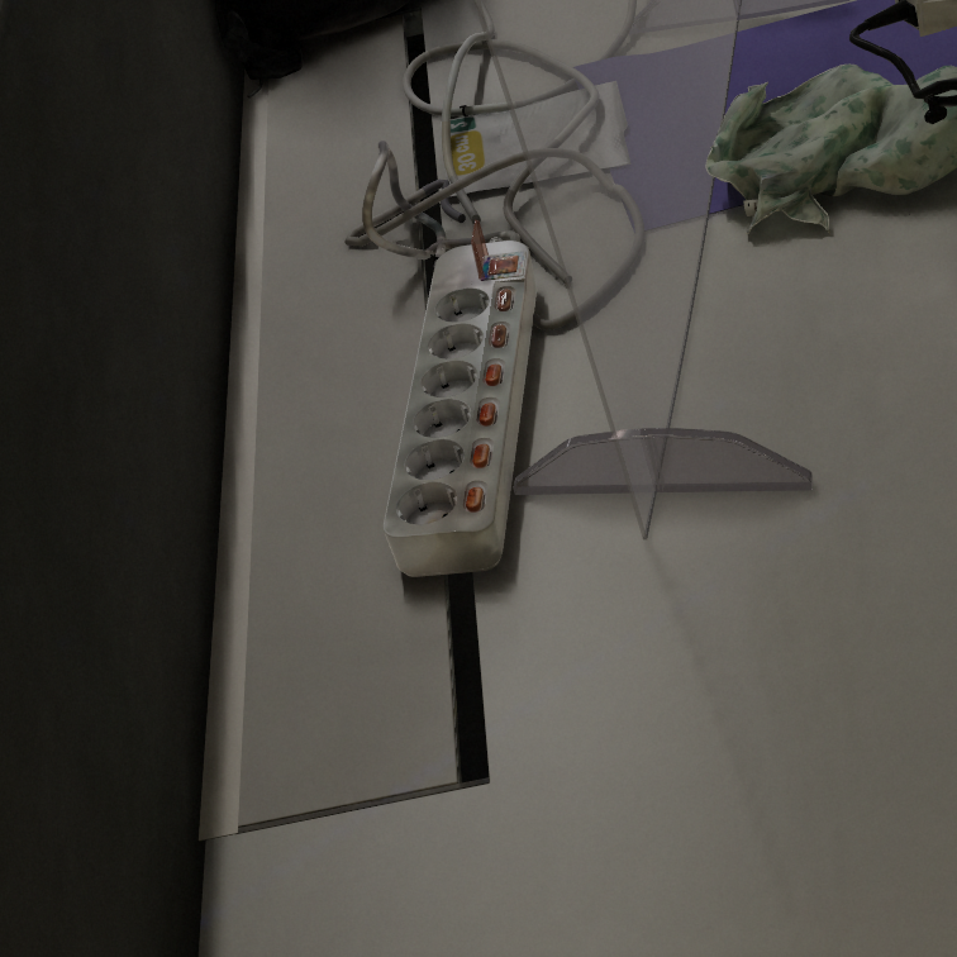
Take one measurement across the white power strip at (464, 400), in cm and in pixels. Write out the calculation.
Real size ≈ 7.7 cm
Edge pixels: (408, 393), (521, 408)
Size in pixels = √((521 - 408)² + (408 - 393)²) = 114 px
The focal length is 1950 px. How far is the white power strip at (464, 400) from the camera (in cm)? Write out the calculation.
Distance from the camera = focal length × real size / size in pixels = 1950 × 7.7 / 114 = 131.7 cm
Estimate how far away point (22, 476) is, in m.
0.937
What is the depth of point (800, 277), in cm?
140.5
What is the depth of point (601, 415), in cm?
133.0
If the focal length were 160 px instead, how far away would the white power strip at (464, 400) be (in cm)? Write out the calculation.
Distance from the camera = focal length × real size / size in pixels = 160 × 7.7 / 114 = 10.8 cm
